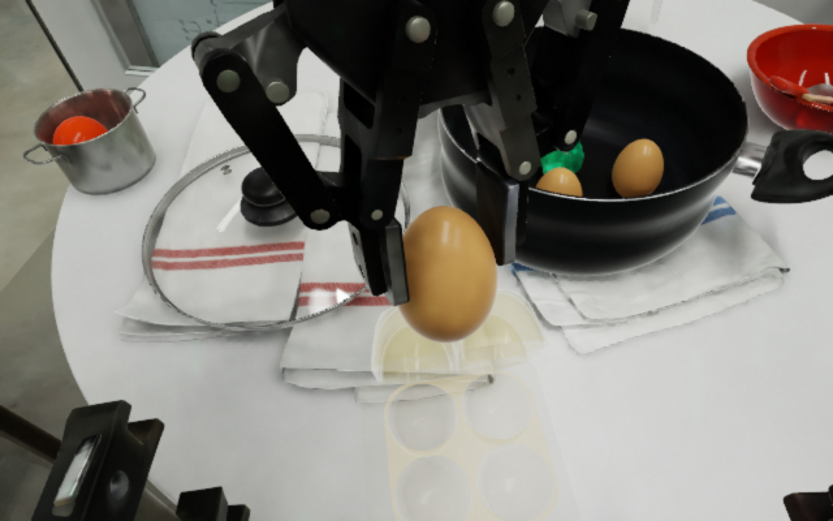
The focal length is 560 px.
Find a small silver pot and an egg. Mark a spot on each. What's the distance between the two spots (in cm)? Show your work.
Small silver pot: pixel (122, 153), depth ~ 55.4 cm
Egg: pixel (454, 293), depth ~ 20.3 cm
Offset across the image ~ 32.8 cm
Depth offset = 55.4 - 20.3 = 35.1 cm
Distance = sqrt(offset across the image**2 + depth offset**2) = sqrt(32.8**2 + 35.1**2) = 48.0 cm
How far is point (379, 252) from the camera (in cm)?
19.3
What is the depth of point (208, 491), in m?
0.220
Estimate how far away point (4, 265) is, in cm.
149.6
